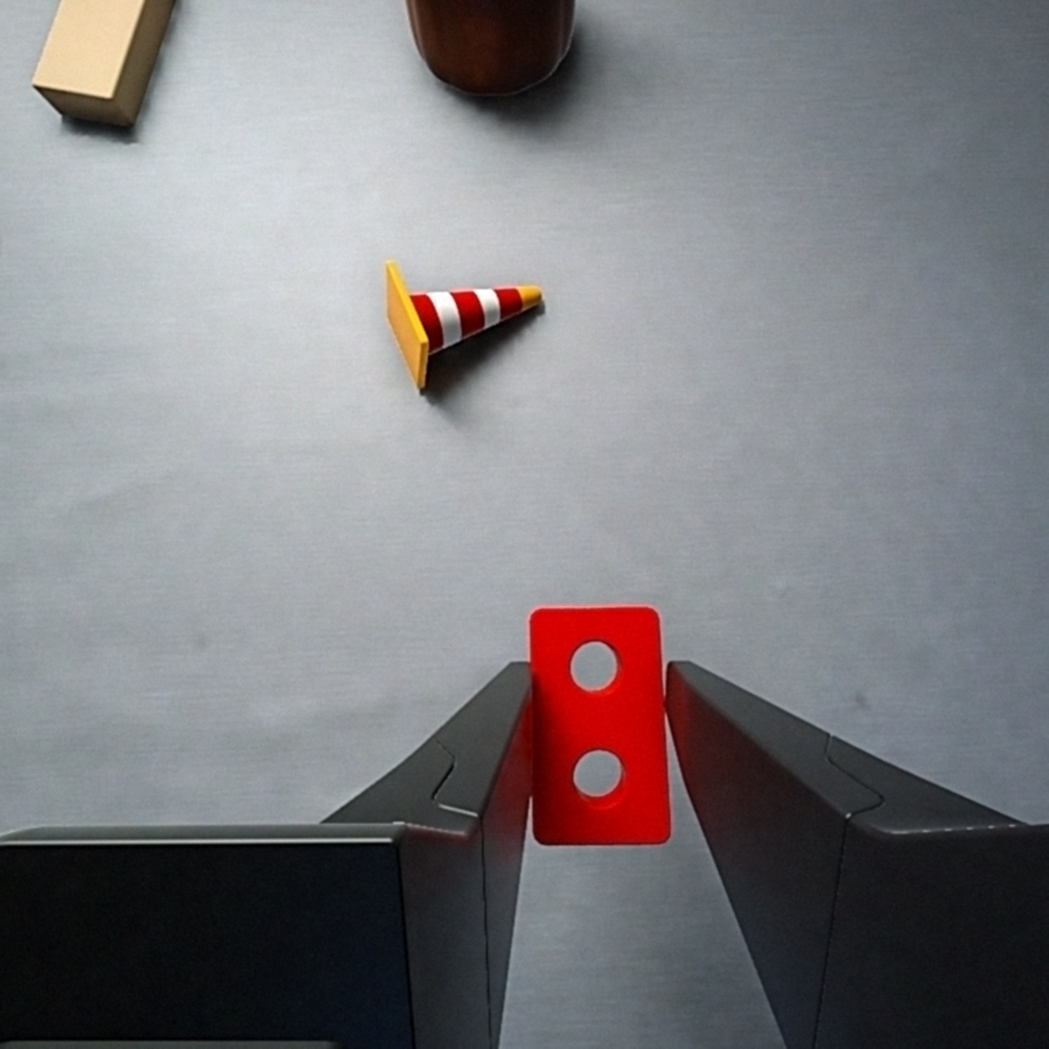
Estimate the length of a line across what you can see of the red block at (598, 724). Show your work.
Actual size: about 4.3 cm
Endpoints: (597, 607), (601, 845)
Size in the image = sqrt((601 - 597)^2 + (845 - 607)^2) = 238 px
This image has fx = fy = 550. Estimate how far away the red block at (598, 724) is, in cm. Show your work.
Distance = focal length * actual size / size in the image = 550 * 4.3 / 238 = 9.9 cm
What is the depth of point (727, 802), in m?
0.077
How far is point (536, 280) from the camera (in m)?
0.184
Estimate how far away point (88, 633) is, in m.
0.169
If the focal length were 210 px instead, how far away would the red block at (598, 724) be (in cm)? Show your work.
Distance = focal length * actual size / size in the image = 210 * 4.3 / 238 = 3.8 cm
